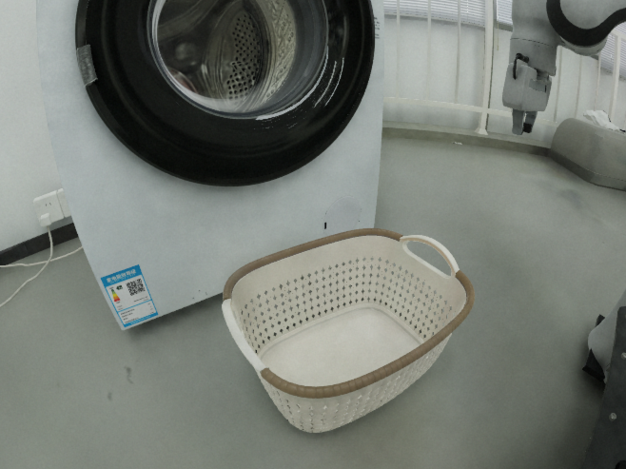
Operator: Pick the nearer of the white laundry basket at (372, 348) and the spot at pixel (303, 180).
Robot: the white laundry basket at (372, 348)
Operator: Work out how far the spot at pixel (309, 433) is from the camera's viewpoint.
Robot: 34.4 cm
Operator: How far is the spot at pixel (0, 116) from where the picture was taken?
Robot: 50.4 cm
